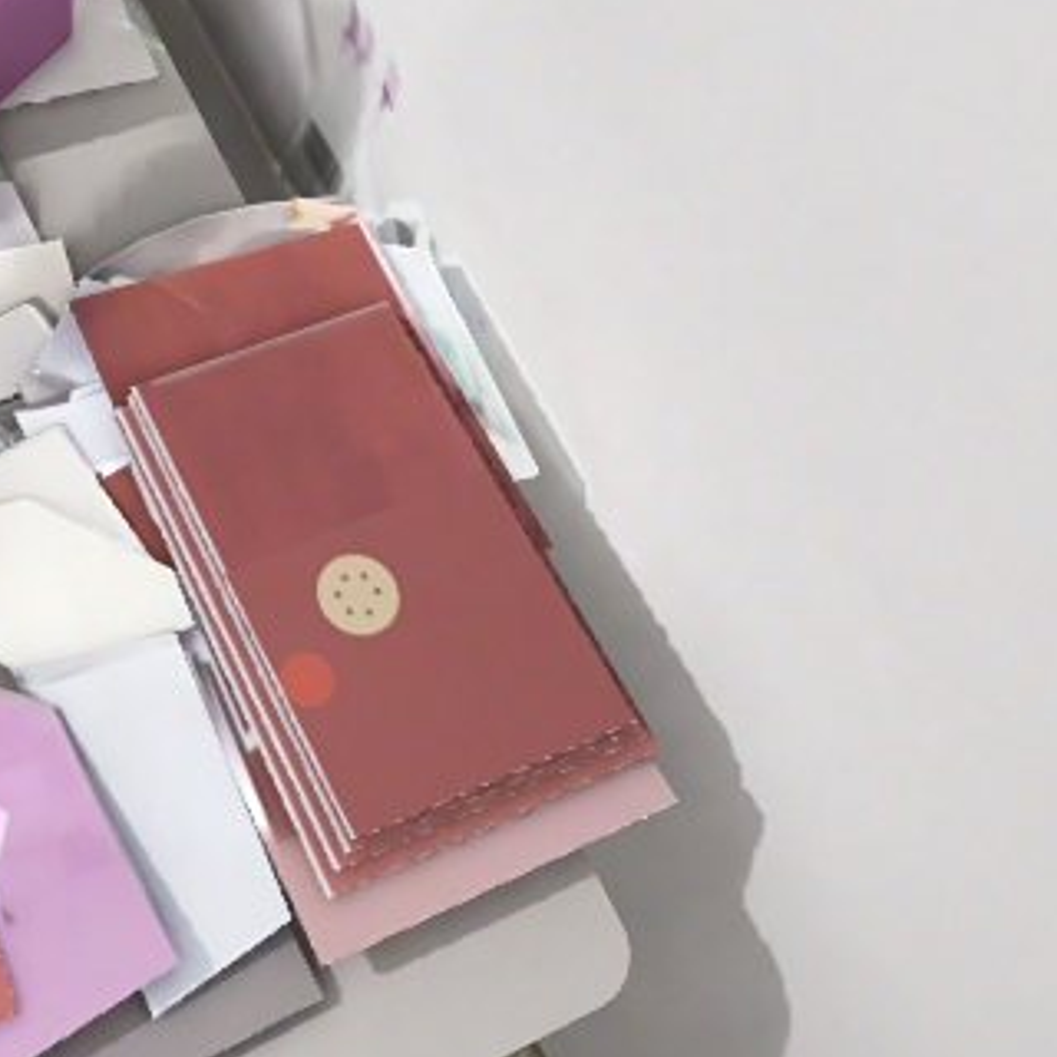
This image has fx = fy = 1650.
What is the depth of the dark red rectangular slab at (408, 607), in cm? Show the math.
Physical size ~ 32.0 cm
Endpoints: (276, 337), (494, 782)
Apparent size = sqrt((494 - 276)**2 + (782 - 337)**2) = 496 px
Distance = focal length * physical size / apparent size = 1650 * 32.0 / 496 = 106.5 cm
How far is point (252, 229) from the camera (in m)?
1.205
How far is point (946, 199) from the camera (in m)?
0.745
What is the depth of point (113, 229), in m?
1.215
